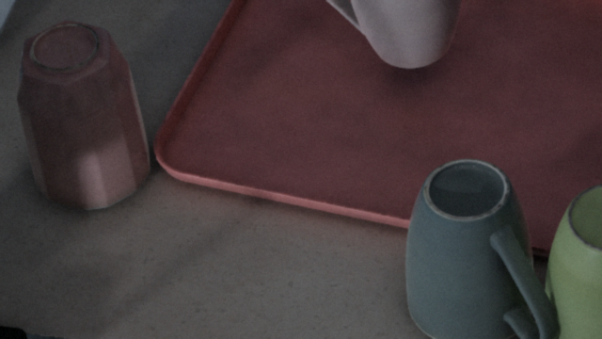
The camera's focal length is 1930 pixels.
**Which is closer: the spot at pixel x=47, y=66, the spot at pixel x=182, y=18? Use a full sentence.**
Out of the spot at pixel x=47, y=66 and the spot at pixel x=182, y=18, closest to the camera is the spot at pixel x=47, y=66.

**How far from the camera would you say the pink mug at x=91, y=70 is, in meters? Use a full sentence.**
The pink mug at x=91, y=70 appears at a camera distance of 1.25 m.

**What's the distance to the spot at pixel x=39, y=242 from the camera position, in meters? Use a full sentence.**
Judging by eye, the spot at pixel x=39, y=242 is 1.30 m from the camera.

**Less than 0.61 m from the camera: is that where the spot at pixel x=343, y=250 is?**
No.

